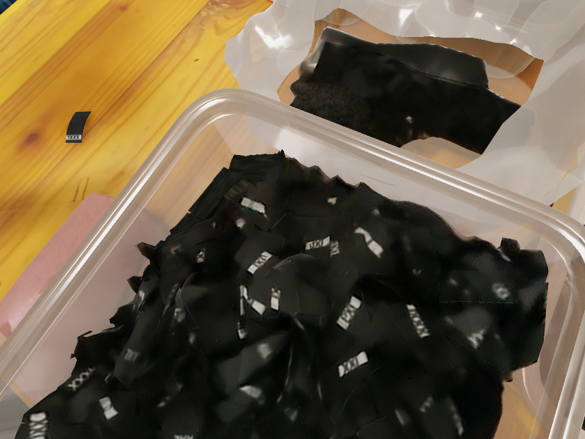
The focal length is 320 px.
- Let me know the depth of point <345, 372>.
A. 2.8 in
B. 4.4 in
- B. 4.4 in
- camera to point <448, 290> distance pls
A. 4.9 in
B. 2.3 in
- A. 4.9 in
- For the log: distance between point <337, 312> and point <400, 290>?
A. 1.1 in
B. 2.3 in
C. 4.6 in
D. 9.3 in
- A. 1.1 in
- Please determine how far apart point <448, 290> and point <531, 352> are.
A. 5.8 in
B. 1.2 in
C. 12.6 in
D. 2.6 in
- B. 1.2 in
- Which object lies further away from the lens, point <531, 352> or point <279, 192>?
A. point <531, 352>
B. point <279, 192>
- B. point <279, 192>
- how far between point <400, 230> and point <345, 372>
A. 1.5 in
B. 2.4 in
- B. 2.4 in
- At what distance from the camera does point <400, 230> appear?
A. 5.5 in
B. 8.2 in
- A. 5.5 in
